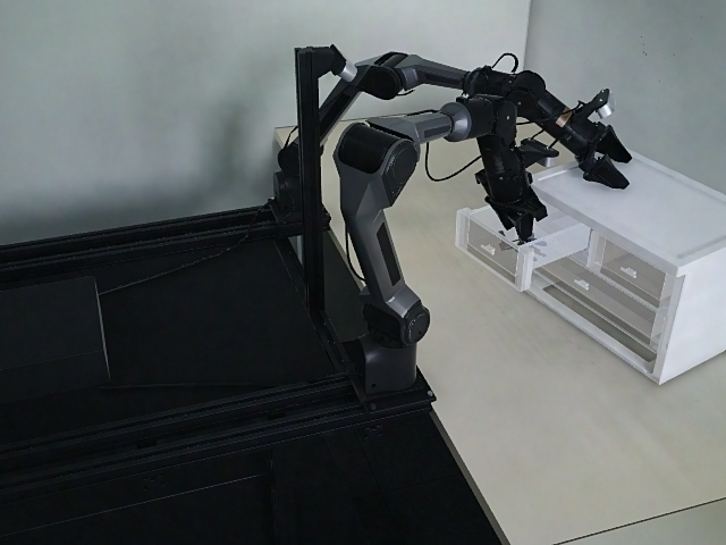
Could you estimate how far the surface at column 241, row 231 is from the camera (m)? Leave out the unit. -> 1.81
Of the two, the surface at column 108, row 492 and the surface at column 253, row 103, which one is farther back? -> surface at column 253, row 103
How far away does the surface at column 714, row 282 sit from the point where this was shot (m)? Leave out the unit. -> 1.37
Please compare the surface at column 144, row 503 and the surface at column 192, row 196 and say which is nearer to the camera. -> surface at column 144, row 503
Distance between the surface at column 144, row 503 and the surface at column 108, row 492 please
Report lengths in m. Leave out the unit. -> 0.07
